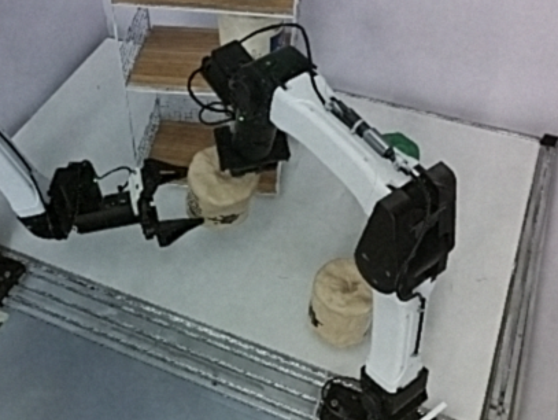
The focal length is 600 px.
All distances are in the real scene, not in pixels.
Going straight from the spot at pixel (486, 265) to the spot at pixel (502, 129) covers 41.7 centimetres.
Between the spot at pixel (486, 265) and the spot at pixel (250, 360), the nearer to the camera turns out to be the spot at pixel (250, 360).
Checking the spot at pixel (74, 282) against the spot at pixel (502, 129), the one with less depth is the spot at pixel (74, 282).
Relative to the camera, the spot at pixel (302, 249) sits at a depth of 117.9 centimetres.
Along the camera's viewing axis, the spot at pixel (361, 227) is 122.2 centimetres out.
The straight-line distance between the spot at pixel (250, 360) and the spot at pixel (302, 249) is 26.3 centimetres.
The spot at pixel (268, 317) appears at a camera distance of 107.3 centimetres.
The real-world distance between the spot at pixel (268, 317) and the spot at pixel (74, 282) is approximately 38.8 centimetres.
